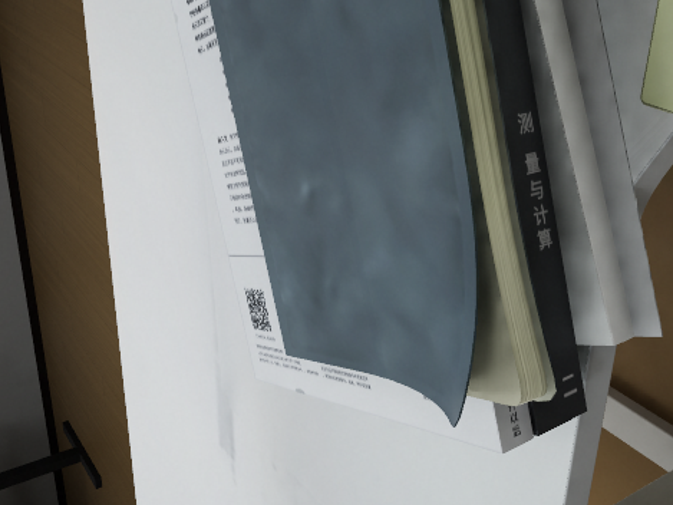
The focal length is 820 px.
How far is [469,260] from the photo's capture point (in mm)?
224

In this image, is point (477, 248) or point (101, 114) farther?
point (101, 114)

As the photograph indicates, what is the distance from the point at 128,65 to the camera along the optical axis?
0.638 metres

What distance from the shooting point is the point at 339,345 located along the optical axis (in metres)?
0.311

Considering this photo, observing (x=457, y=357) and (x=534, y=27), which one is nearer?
(x=457, y=357)

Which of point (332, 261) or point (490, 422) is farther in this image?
point (332, 261)

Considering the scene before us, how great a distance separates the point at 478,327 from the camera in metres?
0.238

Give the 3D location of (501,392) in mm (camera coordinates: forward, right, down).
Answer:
(238, 48, 41)

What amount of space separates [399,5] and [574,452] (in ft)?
0.594

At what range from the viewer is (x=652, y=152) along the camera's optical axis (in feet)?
0.811

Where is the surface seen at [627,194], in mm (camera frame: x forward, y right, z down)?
(258, 94, -19)

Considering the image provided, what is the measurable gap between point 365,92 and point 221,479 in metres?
0.480

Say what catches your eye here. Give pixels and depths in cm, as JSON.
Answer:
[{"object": "dark blue gray book", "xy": [342, 223], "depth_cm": 28.7}, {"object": "thin white book", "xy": [617, 281], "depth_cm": 26.6}]

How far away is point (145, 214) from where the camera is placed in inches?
26.85

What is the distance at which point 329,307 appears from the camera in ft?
1.018

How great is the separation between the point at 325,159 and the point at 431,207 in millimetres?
61

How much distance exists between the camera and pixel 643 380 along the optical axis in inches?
46.44

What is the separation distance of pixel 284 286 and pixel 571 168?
13.0 cm
